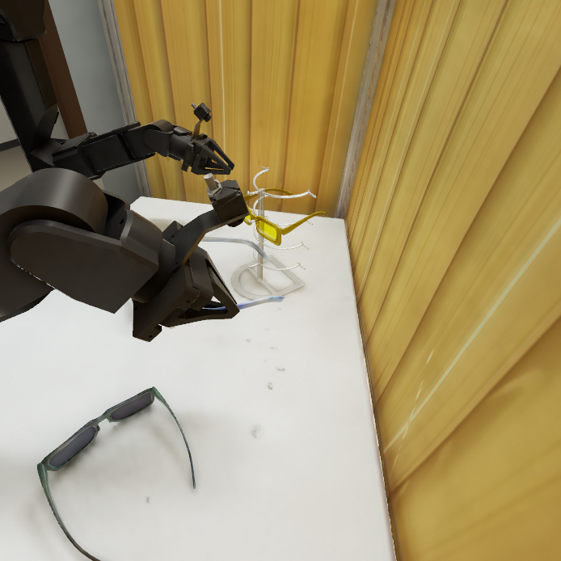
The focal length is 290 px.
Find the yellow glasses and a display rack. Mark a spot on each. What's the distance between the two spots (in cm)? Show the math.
Yellow glasses: at (270, 232), depth ≈ 54.0 cm
Display rack: at (259, 263), depth ≈ 64.5 cm
Gap across the image ≈ 6.4 cm
Depth gap = 64.5 − 54.0 = 10.5 cm
Straight-line distance = √(gap across the image² + depth gap²) = √(6.4² + 10.5²) = 12.3 cm
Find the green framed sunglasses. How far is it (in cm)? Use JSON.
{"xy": [50, 460], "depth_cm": 34.8}
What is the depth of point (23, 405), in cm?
42.9
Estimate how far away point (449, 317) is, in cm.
28.4
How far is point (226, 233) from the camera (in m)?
0.85
